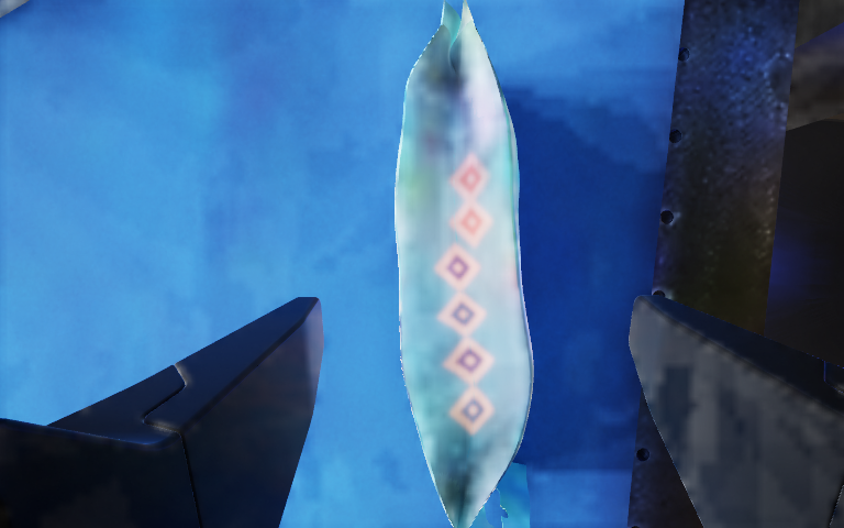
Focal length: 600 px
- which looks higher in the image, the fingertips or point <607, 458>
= the fingertips
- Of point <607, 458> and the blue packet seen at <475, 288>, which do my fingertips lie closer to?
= blue packet seen at <475, 288>
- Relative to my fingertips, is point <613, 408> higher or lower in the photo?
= lower
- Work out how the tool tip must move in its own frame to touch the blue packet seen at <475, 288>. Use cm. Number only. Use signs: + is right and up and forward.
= [0.3, -1.2, 4.2]
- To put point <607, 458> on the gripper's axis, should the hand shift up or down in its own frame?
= down
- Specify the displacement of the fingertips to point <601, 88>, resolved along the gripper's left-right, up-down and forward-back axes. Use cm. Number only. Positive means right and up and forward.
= [5.5, 2.7, 13.0]
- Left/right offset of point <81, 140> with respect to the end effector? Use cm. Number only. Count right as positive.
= -13.9
